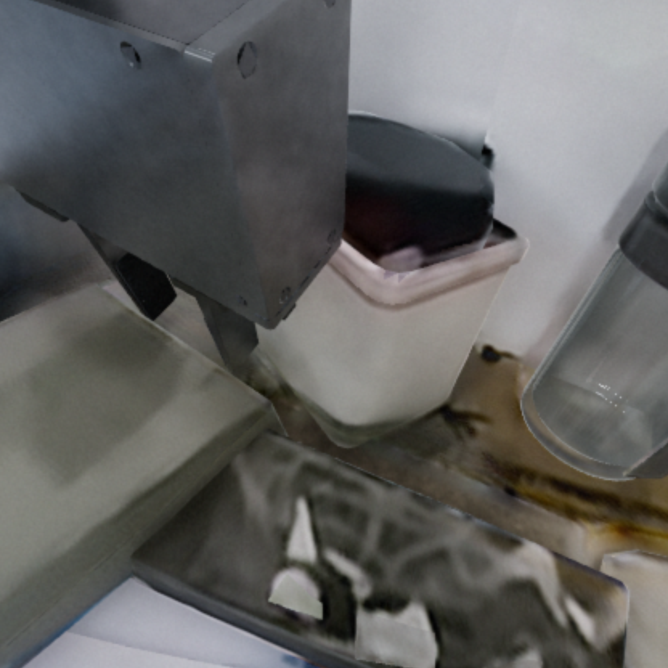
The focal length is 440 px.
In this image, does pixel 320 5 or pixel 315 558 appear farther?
pixel 315 558

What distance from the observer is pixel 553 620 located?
160 millimetres

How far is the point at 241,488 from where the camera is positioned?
176 millimetres

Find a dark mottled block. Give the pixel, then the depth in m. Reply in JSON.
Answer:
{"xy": [437, 622], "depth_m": 0.156}

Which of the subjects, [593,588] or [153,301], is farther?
[153,301]

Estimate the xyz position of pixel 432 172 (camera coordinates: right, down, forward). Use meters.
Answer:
(0.043, -0.072, 0.201)

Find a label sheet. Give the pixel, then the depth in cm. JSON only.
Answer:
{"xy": [127, 615], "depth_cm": 16.3}

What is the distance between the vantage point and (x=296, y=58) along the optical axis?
0.09m

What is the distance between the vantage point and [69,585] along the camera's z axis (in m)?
0.14

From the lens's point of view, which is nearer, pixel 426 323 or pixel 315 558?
pixel 315 558

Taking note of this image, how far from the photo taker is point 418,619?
0.510 feet

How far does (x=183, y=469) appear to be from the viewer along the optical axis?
164 mm

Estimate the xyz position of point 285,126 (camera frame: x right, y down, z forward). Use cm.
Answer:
(-1.0, -4.3, 9.2)

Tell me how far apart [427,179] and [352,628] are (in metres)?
0.18

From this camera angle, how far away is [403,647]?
0.15 metres

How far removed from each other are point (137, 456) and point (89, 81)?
0.13 m

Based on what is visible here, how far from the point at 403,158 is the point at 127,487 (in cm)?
18.4

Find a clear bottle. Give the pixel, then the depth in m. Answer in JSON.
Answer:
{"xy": [662, 358], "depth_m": 0.191}

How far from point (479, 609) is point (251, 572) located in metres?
0.08

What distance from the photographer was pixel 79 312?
0.714ft
